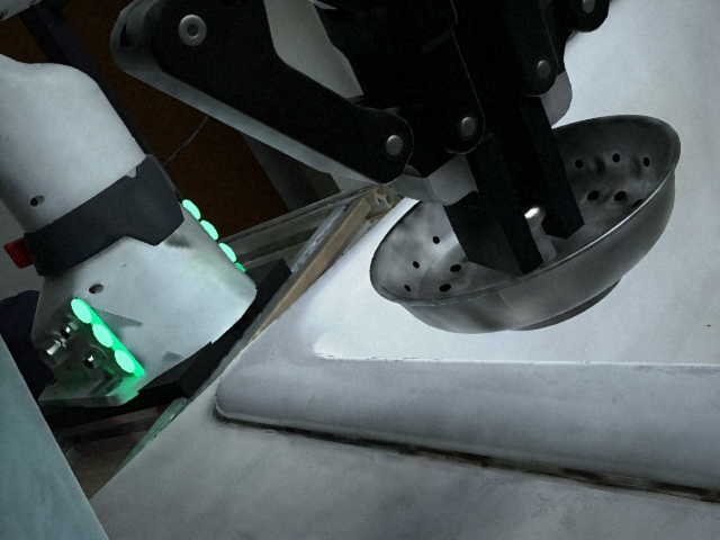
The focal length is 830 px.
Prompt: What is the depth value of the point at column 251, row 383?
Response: It's 41.9 cm away.

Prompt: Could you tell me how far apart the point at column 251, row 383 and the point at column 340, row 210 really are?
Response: Around 42.3 cm.

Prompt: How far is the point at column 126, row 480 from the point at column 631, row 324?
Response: Estimated: 37.6 cm.

